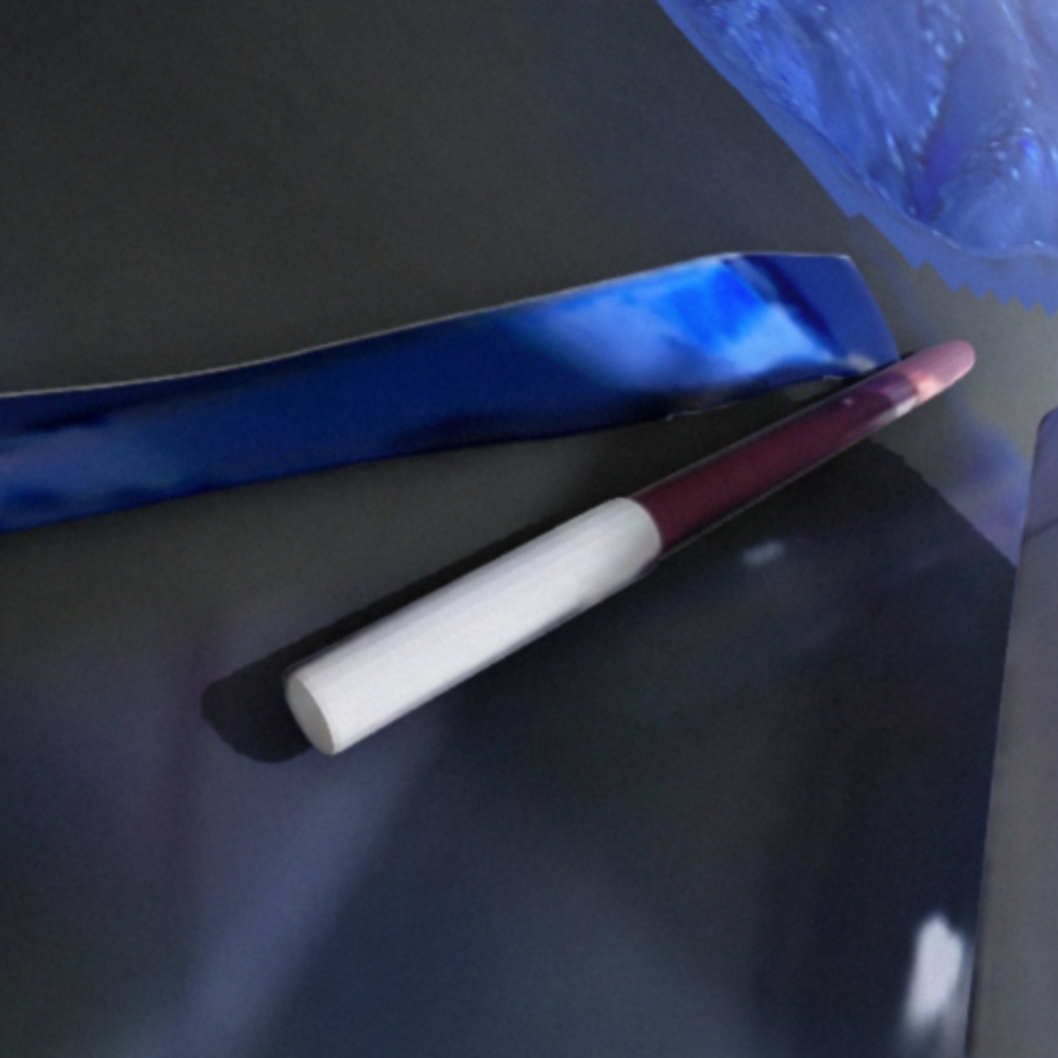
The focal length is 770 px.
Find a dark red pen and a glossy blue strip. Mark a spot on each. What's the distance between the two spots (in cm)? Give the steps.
Dark red pen: at (735, 470), depth: about 11.9 cm
Glossy blue strip: at (158, 434), depth: about 8.4 cm
Difference across the image: about 6.7 cm
Depth difference = 11.9 - 8.4 = 3.5 cm
Straight-line distance = sqrt(difference across the image^2 + depth difference^2) = sqrt(6.7^2 + 3.5^2) = 7.6 cm
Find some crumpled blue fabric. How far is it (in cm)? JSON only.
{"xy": [983, 26], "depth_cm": 17.4}
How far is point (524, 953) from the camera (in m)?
0.09
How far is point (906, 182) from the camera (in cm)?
17.4
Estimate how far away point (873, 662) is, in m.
0.14
